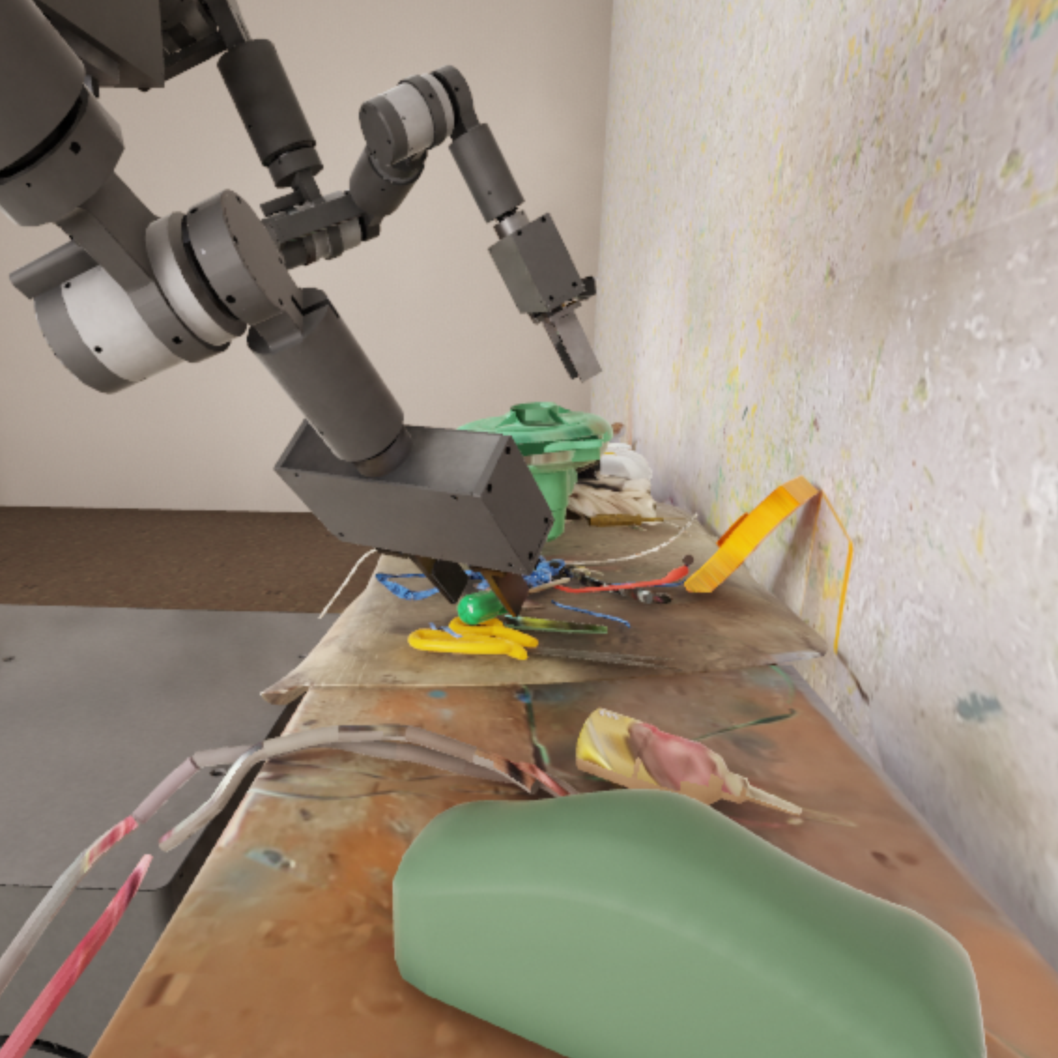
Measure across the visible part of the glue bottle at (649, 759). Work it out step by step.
Physical size ≈ 7.1 cm
Endpoints: (579, 734), (723, 786)
Size in the image = √((723 − 579)² + (786 − 734)²) = 153 px
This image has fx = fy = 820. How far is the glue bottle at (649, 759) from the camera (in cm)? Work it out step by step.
Depth = focal length × physical size ÷ size in the image = 820 × 7.1 ÷ 153 = 38.1 cm
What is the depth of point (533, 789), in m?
0.389
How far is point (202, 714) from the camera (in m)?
0.754
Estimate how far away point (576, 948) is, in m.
0.239
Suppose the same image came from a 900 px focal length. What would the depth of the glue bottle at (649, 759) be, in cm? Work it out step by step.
Depth = focal length × physical size ÷ size in the image = 900 × 7.1 ÷ 153 = 41.8 cm
